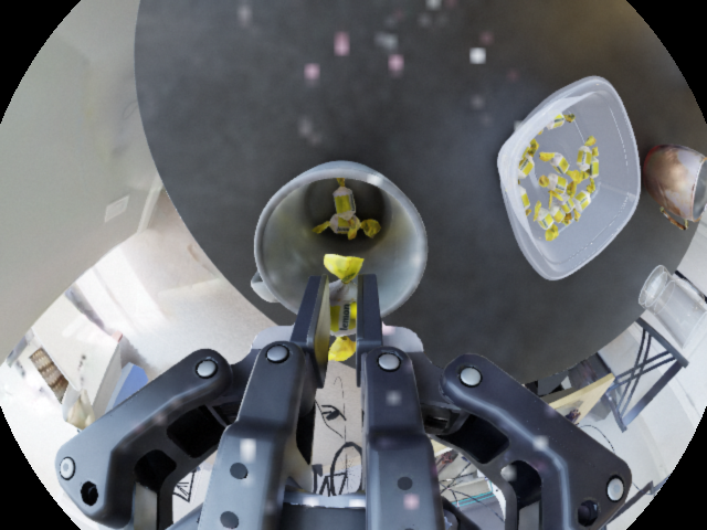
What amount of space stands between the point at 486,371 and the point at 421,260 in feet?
0.273

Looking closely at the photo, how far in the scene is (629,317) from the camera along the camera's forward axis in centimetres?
32.6

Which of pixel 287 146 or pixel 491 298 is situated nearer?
pixel 287 146

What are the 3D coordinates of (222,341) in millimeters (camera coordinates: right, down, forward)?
(-780, 457, 1383)

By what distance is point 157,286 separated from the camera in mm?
1179

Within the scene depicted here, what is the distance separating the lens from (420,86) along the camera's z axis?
172mm

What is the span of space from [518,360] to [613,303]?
0.219 meters

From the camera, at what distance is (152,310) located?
1.274 metres

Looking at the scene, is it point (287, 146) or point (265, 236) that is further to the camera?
point (287, 146)

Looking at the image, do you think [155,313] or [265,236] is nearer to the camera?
[265,236]

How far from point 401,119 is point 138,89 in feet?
0.846

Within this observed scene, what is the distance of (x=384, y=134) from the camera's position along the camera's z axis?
0.636 feet

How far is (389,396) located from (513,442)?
0.030 meters

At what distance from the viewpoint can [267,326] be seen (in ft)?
4.290

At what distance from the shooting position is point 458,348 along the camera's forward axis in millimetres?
323

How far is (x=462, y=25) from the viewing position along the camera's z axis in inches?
5.51

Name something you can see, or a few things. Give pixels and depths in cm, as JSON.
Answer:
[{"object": "sweet", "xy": [556, 162], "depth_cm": 18.4}]

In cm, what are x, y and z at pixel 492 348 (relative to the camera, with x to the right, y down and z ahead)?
(19.9, 12.0, 32.8)
